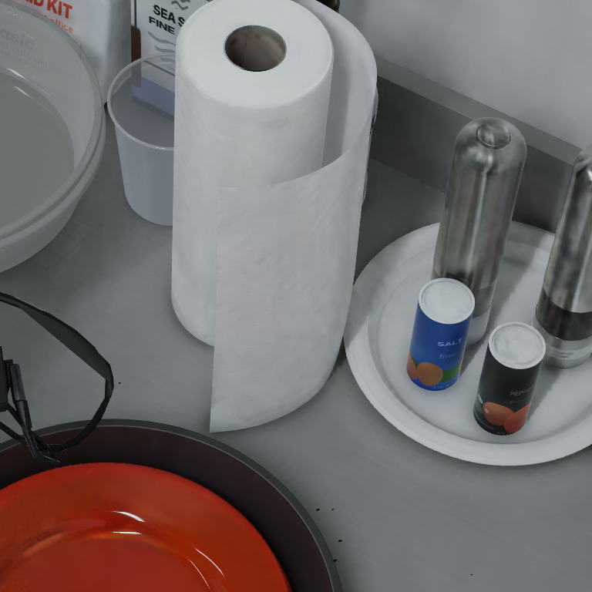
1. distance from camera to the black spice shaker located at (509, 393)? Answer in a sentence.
From where the picture was taken, the black spice shaker located at (509, 393) is about 140 cm away.
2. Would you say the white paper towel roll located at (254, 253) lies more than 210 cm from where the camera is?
no
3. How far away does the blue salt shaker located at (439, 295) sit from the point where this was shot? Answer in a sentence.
The camera is separated from the blue salt shaker located at (439, 295) by 141 cm.
